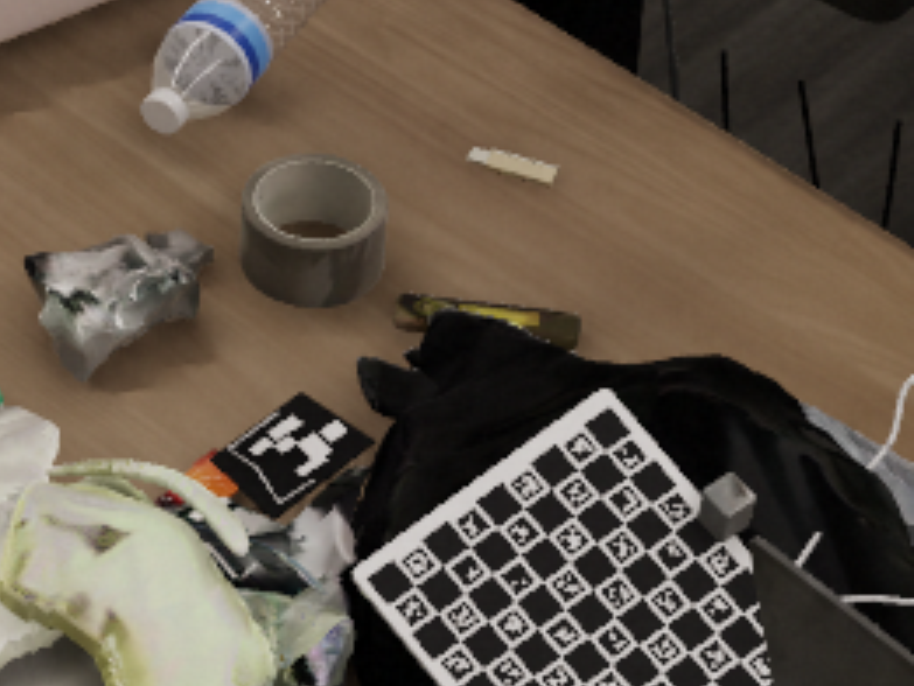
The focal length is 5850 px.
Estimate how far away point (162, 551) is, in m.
3.218
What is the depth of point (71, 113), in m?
3.695
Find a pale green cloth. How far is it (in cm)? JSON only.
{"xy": [180, 666], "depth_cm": 317.8}
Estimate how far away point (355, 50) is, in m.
3.736
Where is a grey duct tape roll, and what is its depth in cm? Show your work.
Position in the image: (327, 271)
Endpoints: (241, 231), (385, 231)
Size in pixels = 385 - 241 = 144 px
True size ≈ 8.7 cm
Depth = focal length * true size / size in pixels = 5850 * 8.7 / 144 = 353.4 cm
